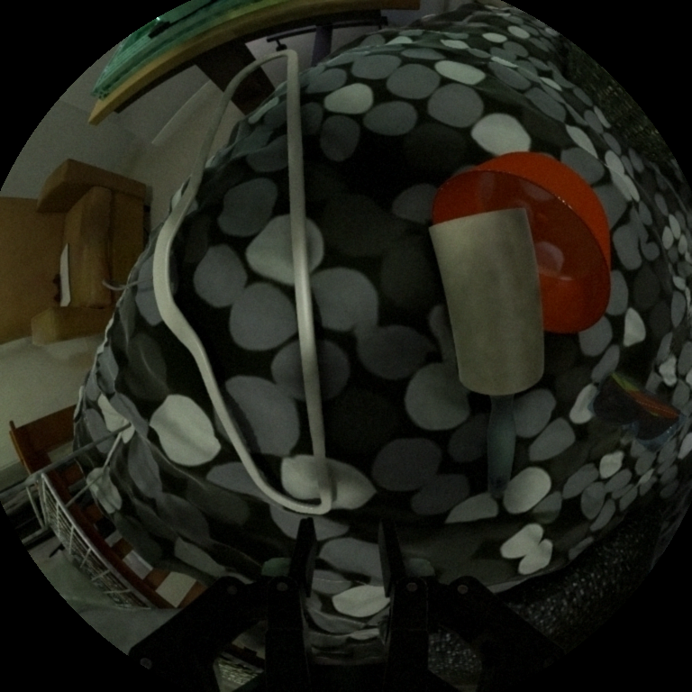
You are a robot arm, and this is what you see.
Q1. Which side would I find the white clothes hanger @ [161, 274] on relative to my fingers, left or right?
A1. To bring the tool in line with the white clothes hanger, nudge it left.

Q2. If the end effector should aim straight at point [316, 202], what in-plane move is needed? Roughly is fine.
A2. The gripper is lined up with point [316, 202] once it moves 2 centimeters left and 18 centimeters up.

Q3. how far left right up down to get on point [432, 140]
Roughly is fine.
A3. The in-plane displacement between the gripper axis and point [432, 140] amounts to 6 centimeters right and 23 centimeters up.

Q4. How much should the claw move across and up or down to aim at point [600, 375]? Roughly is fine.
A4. The planar move that aligns the end effector with point [600, 375] is 23 centimeters right and 6 centimeters up.

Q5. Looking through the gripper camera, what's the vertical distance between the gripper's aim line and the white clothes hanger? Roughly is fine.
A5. Measured in the wrist cam image, the white clothes hanger's vertical distance from the end effector's aim line is 14 centimeters up.

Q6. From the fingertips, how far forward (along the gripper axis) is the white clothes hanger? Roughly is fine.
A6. Projected onto the approach axis, the distance from the fingertips to the white clothes hanger comes to 8 centimeters.

